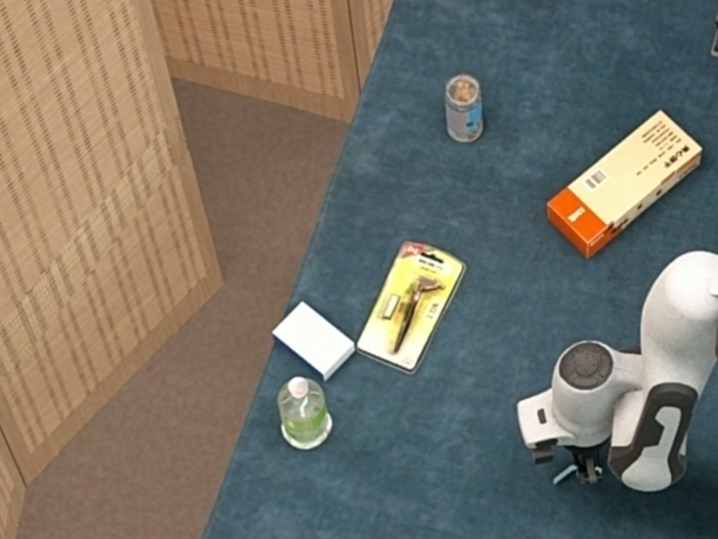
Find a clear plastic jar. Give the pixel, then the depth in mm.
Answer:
[463,130], 4081 mm

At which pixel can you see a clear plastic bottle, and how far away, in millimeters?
(313, 422), 3838 millimeters

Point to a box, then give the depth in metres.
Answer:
(592, 225), 3.985 metres

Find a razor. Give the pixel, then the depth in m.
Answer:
(405, 329), 3.969 m

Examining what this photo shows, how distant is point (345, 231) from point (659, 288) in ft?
2.802

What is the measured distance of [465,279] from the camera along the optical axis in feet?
13.181

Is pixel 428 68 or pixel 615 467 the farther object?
pixel 428 68

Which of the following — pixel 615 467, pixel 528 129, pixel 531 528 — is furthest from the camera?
pixel 528 129

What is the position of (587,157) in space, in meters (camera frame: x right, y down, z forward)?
(0.340, -0.167, 4.093)

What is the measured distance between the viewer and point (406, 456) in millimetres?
3902

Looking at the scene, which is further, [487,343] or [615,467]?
[487,343]

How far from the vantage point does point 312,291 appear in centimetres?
402.5

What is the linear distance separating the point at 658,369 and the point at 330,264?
787 mm

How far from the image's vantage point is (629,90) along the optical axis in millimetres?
4137

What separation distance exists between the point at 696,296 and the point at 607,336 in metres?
0.703

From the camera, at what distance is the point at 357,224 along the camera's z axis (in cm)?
406.8

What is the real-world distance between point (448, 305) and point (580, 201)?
0.245 m

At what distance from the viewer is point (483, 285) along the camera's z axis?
157.94 inches

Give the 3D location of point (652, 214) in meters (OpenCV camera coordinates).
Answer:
(0.431, -0.080, 4.044)

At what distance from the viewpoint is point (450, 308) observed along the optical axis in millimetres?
3998

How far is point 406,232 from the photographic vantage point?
13.311 feet
